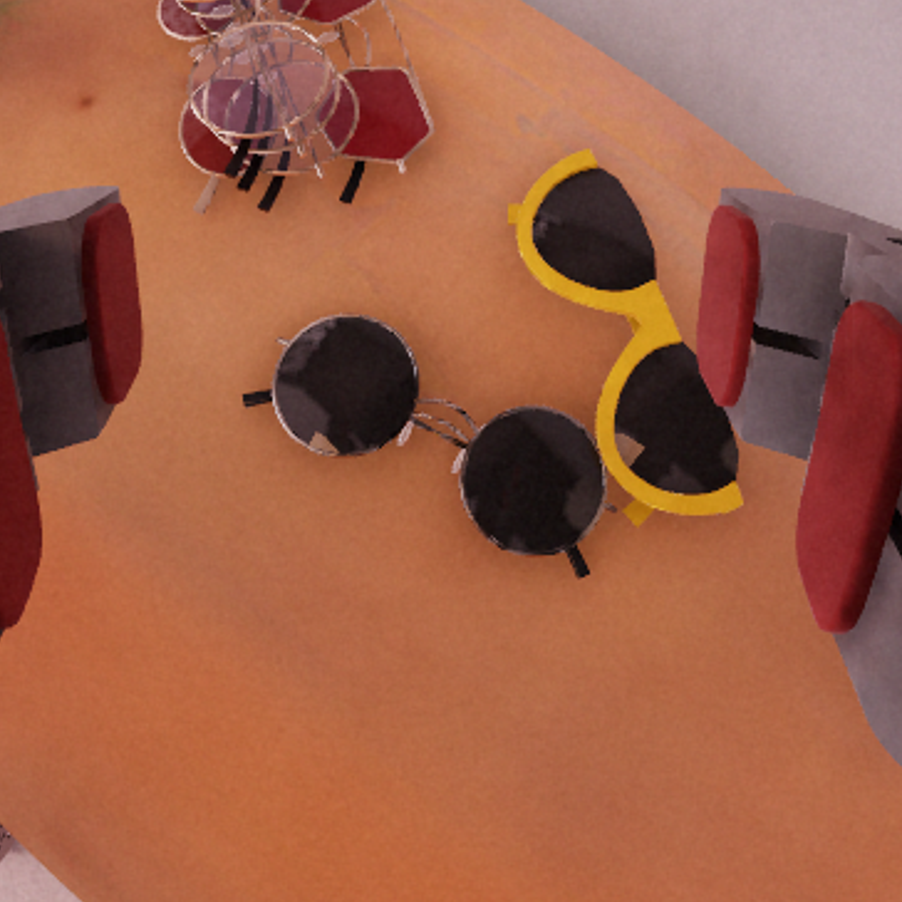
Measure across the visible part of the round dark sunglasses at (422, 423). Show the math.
Physical size ≈ 12.0 cm
Edge pixels: (282, 351), (599, 515)
Size in the image = √((599 − 282)² + (515 − 351)²) = 357 px
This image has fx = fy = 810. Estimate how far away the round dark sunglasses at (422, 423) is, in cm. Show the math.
Depth = focal length × physical size ÷ size in the image = 810 × 12.0 ÷ 357 = 27.2 cm
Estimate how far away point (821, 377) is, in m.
0.10
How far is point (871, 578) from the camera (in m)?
0.07
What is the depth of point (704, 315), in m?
0.14
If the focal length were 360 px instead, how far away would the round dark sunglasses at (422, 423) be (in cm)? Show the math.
Depth = focal length × physical size ÷ size in the image = 360 × 12.0 ÷ 357 = 12.1 cm
